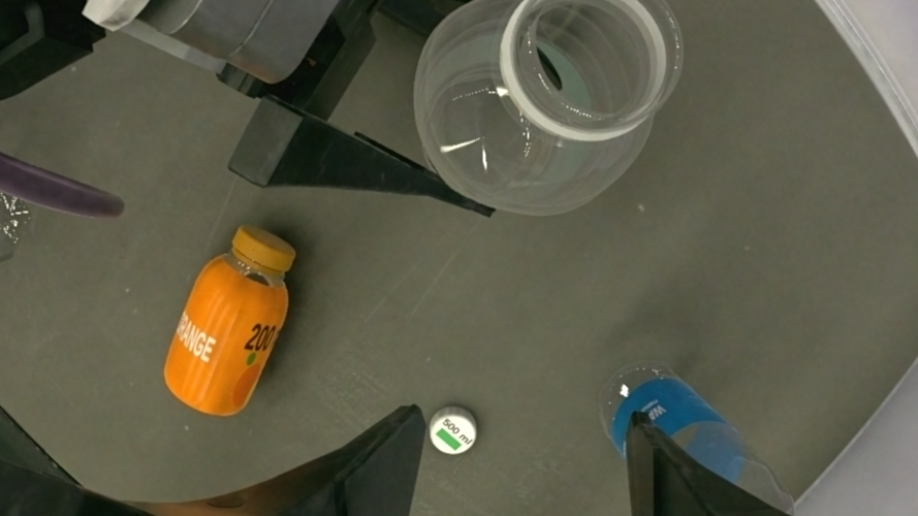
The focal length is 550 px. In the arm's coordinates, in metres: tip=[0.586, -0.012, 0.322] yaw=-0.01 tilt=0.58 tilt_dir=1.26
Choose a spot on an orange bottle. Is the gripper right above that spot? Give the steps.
Orange bottle: pixel (239, 351)
Going straight down, the gripper lands at: (473, 256)
Error right in the image ~ -0.144 m
Error up in the image ~ -0.044 m
Image right, in the arm's axes = (cos(yaw), sin(yaw)) = (cos(-0.01), sin(-0.01)) = (1.000, -0.010)
Image up, in the arm's axes = (-sin(yaw), cos(yaw)) = (0.010, 1.000)
Move = error right * image right + error up * image up = -0.144 * (1.000, -0.010) + (-0.044) * (0.010, 1.000) = (-0.144, -0.043) m
New position = tip + move = (0.586, -0.012) + (-0.144, -0.043) = (0.442, -0.055) m
Length of the move = sqrt((-0.144)**2 + (-0.043)**2) = 0.150 m
Lined up (within 0.02 m)? 0.150 >= 0.02, so no
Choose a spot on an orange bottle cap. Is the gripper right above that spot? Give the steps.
Orange bottle cap: pixel (261, 239)
Going straight down, the gripper lands at: (473, 256)
Error right in the image ~ -0.127 m
Error up in the image ~ 0.019 m
Image right, in the arm's axes = (cos(yaw), sin(yaw)) = (cos(-0.01), sin(-0.01)) = (1.000, -0.010)
Image up, in the arm's axes = (-sin(yaw), cos(yaw)) = (0.010, 1.000)
Move = error right * image right + error up * image up = -0.127 * (1.000, -0.010) + 0.019 * (0.010, 1.000) = (-0.127, 0.020) m
New position = tip + move = (0.586, -0.012) + (-0.127, 0.020) = (0.459, 0.008) m
Length of the move = sqrt((-0.127)**2 + 0.020**2) = 0.129 m
Lined up (within 0.02 m)? 0.129 >= 0.02, so no
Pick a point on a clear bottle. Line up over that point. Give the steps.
Clear bottle: pixel (621, 51)
Going straight down, the gripper lands at: (473, 256)
Error right in the image ~ 0.030 m
Error up in the image ~ 0.093 m
Image right, in the arm's axes = (cos(yaw), sin(yaw)) = (cos(-0.01), sin(-0.01)) = (1.000, -0.010)
Image up, in the arm's axes = (-sin(yaw), cos(yaw)) = (0.010, 1.000)
Move = error right * image right + error up * image up = 0.030 * (1.000, -0.010) + 0.093 * (0.010, 1.000) = (0.031, 0.093) m
New position = tip + move = (0.586, -0.012) + (0.031, 0.093) = (0.617, 0.081) m
Length of the move = sqrt(0.031**2 + 0.093**2) = 0.098 m
Lined up before moving (within 0.02 m)? 0.098 >= 0.02, so no
